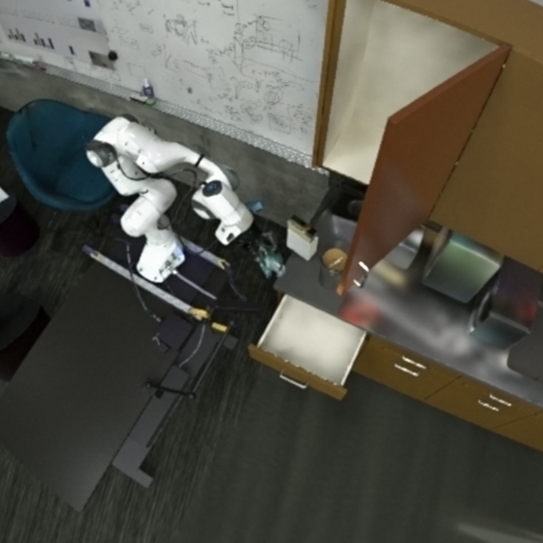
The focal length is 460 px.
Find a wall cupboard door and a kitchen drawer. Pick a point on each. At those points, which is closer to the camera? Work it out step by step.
Wall cupboard door: at (393, 200), depth ≈ 111.8 cm
Kitchen drawer: at (333, 351), depth ≈ 206.7 cm
Comparison: 111.8 < 206.7
Closer to the camera: wall cupboard door
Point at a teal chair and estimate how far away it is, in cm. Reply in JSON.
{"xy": [71, 174], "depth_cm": 279.2}
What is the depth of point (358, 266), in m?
1.356
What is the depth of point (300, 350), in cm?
206.0
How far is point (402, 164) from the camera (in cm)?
96.9
